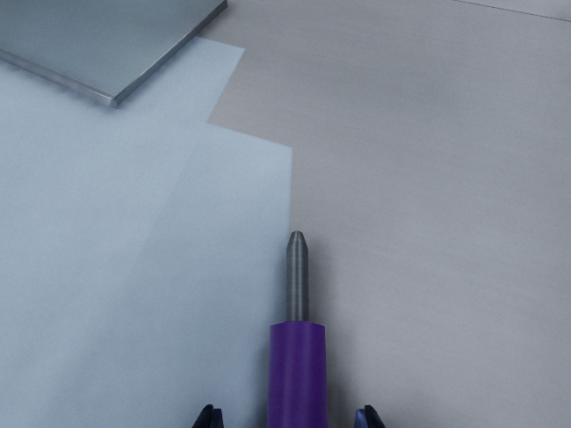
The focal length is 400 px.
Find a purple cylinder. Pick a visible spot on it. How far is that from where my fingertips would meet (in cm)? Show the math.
Where the fingertips would meet: pixel (288, 421), depth ≈ 9.8 cm
Purple cylinder: pixel (293, 380), depth ≈ 9.9 cm
Ahead = object depth - fingertip depth = 9.9 - 9.8 = 0.1 cm
Right of the fingertips ≈ 0.1 cm
Down from the fingertips ≈ -1.0 cm
Distance = sqrt(ahead^2 + right^2 + down^2) = sqrt(0.1^2 + 0.1^2 + (-1.0)^2) = 1.0 cm
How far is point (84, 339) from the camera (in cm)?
11.9
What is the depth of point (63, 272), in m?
0.13
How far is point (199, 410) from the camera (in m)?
0.11
